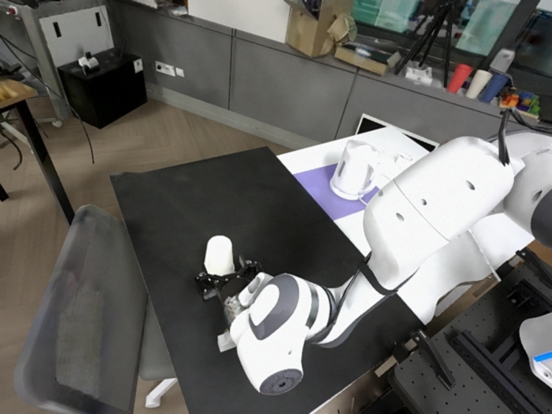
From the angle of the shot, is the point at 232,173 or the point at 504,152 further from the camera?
the point at 232,173

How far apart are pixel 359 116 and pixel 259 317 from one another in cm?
203.0

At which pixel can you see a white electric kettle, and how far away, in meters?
[350,180], 1.108 meters

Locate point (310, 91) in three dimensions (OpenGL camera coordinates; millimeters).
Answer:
(252, 834, -2264)

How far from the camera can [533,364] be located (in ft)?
2.08

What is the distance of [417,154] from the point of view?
1470mm

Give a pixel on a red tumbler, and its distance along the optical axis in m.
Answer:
[459, 79], 1.887 m

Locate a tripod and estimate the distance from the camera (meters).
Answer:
(417, 45), 1.927 meters

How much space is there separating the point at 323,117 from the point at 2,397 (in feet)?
7.50

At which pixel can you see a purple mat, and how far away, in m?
(337, 204), 1.138 m

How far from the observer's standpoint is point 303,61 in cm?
215.1

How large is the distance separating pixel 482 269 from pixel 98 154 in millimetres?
2355

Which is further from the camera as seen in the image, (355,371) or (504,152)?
(355,371)

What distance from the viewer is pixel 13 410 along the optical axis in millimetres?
1159

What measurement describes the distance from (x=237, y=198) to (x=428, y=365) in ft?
2.33

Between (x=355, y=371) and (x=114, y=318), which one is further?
(x=114, y=318)

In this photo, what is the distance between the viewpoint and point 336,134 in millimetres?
2396

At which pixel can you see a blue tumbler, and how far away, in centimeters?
(495,80), 182.7 centimeters

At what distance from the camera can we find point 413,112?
2.09 m

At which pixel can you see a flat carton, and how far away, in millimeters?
[350,57], 2030 millimeters

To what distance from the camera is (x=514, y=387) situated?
0.63 metres

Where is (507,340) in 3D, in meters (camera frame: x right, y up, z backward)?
(0.514, -0.296, -0.695)

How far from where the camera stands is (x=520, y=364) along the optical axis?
0.70 m
